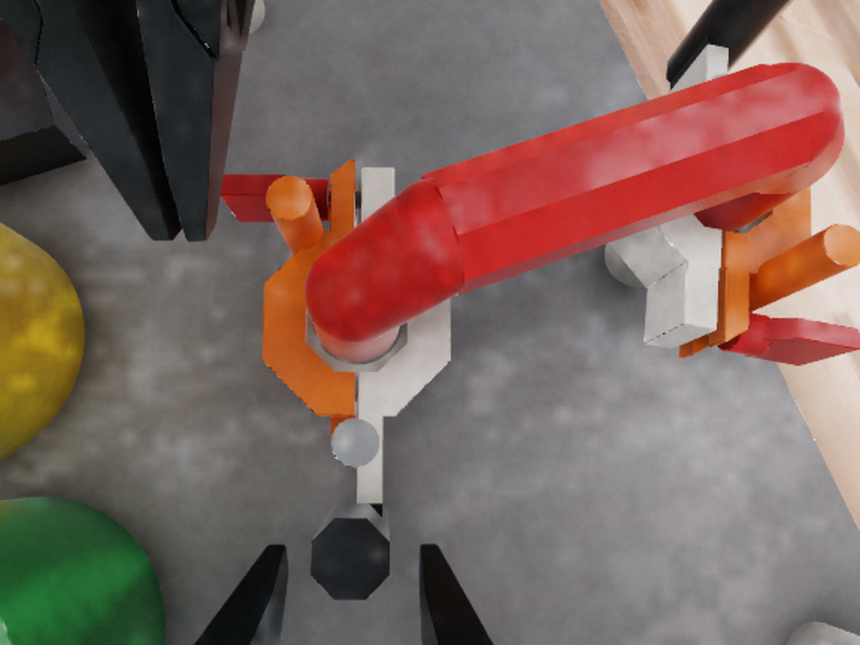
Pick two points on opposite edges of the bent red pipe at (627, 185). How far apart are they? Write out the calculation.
Physical size ≈ 11.0 cm
Opposite edges: (307, 319), (840, 97)
Size in pixels = √((840 - 307)² + (319 - 97)²) = 577 px
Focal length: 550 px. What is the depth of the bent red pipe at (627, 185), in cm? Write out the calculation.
Depth = focal length × physical size / size in pixels = 550 × 11.0 / 577 = 10.5 cm
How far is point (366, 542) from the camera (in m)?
0.119
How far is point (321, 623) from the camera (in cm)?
18.3
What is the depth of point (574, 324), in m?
0.203
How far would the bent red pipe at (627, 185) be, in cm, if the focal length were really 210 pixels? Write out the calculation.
Depth = focal length × physical size / size in pixels = 210 × 11.0 / 577 = 4.0 cm
